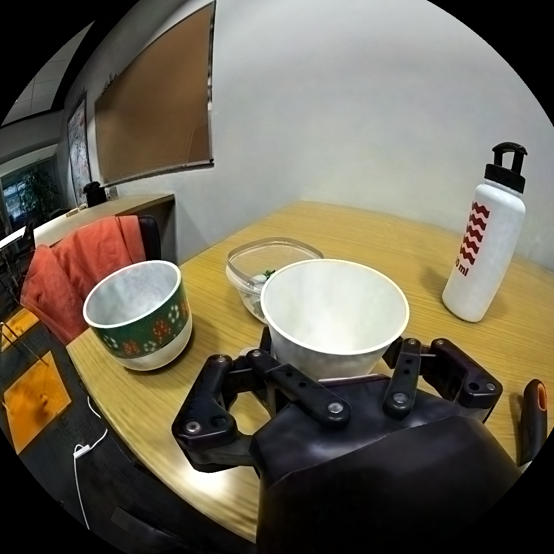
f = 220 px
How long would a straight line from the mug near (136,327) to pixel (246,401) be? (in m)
about 0.123 metres
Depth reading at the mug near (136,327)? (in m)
about 0.153 metres
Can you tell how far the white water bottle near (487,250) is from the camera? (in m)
about 0.196 metres
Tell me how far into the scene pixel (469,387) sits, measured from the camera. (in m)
about 0.061 metres
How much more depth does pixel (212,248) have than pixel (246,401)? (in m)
about 0.290 metres
